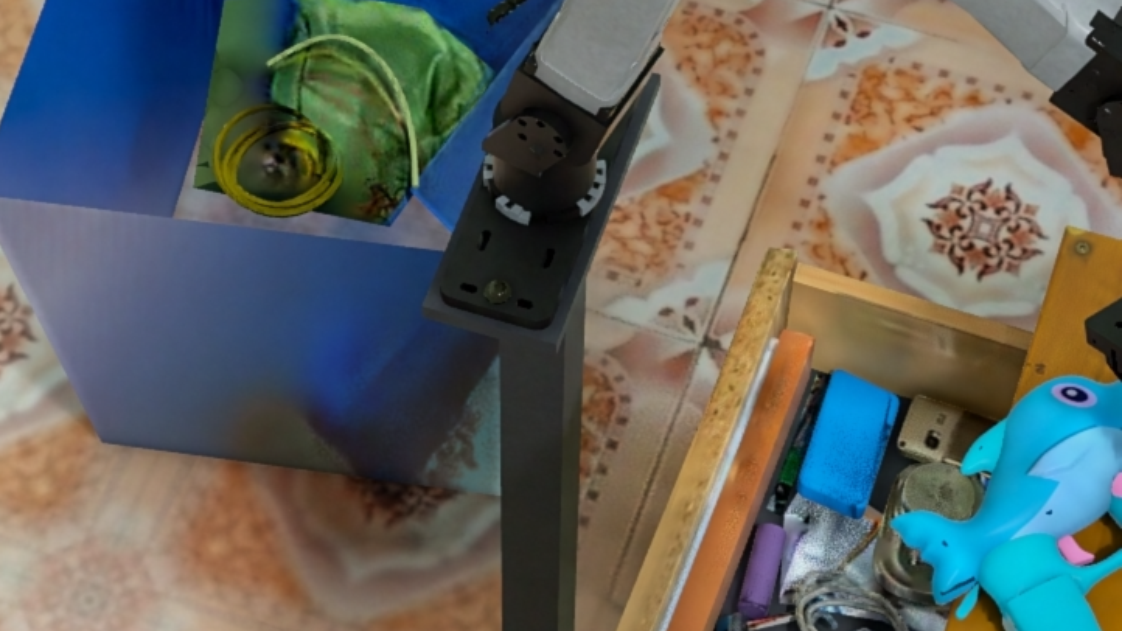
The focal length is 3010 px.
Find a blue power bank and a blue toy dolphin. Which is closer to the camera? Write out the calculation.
Blue power bank: pixel (841, 468), depth ≈ 184.3 cm
Blue toy dolphin: pixel (1066, 484), depth ≈ 165.6 cm
Depths: 165.6 < 184.3
Closer to the camera: blue toy dolphin
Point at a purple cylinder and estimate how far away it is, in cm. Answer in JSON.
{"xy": [763, 558], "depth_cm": 182.3}
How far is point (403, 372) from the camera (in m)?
2.357
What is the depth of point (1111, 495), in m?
1.665
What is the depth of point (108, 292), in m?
2.322
